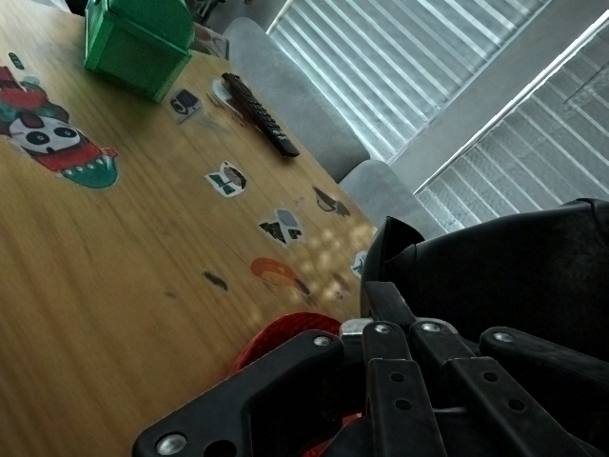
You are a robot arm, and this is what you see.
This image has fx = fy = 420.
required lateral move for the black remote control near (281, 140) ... Left.
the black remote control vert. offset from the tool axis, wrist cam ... Up 4.6 centimeters.
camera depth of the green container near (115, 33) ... 38.0 centimeters.
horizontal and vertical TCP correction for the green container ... Left 19.5 centimeters and up 14.8 centimeters.
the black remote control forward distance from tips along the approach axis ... 41.6 centimeters.
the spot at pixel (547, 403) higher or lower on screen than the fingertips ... Lower.
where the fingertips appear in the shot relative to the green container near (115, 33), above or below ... Below.
